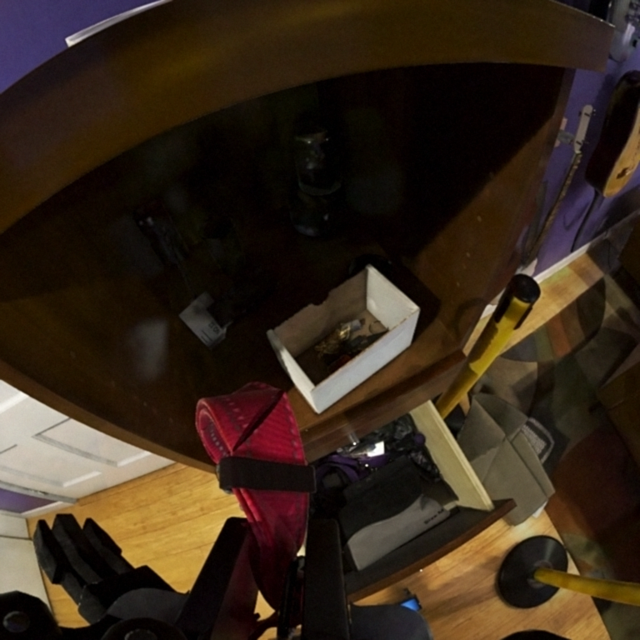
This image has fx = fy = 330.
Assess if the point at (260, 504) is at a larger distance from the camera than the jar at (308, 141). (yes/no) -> no
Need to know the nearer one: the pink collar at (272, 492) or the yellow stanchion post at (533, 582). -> pink collar
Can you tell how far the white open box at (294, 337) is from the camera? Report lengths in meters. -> 0.382
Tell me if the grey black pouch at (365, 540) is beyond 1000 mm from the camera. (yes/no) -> no
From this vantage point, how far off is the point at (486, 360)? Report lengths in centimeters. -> 72.5
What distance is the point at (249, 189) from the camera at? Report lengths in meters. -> 0.522
